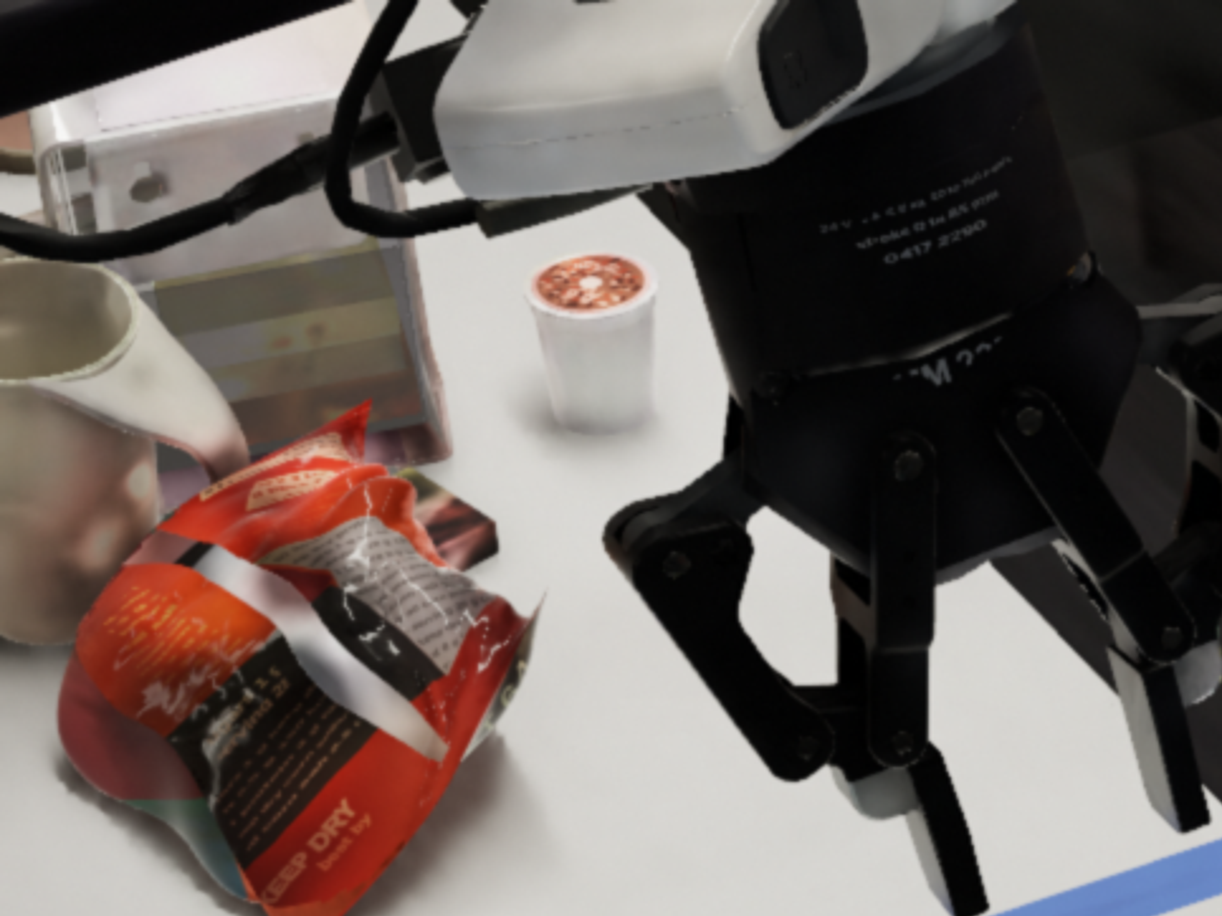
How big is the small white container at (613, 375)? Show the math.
Actual size ~ 6.3 cm
Edge pixels: (592, 251), (592, 434)
Size in pixels = 434 - 251 = 183 px
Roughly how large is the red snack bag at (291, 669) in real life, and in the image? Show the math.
Actual size ~ 11.4 cm
Edge pixels: (168, 824), (412, 519)
Size in pixels = sqrt((412 - 168)**2 + (824 - 519)**2) = 391 px
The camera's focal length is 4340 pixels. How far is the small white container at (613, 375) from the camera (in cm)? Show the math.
Depth = focal length * actual size / size in pixels = 4340 * 6.3 / 183 = 149.4 cm
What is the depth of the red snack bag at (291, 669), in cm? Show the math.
Depth = focal length * actual size / size in pixels = 4340 * 11.4 / 391 = 126.5 cm
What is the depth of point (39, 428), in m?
1.308
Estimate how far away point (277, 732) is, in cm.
124.5
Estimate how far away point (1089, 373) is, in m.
0.838
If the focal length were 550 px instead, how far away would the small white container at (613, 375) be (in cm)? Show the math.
Depth = focal length * actual size / size in pixels = 550 * 6.3 / 183 = 18.9 cm
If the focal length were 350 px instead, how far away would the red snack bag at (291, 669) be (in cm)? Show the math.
Depth = focal length * actual size / size in pixels = 350 * 11.4 / 391 = 10.2 cm
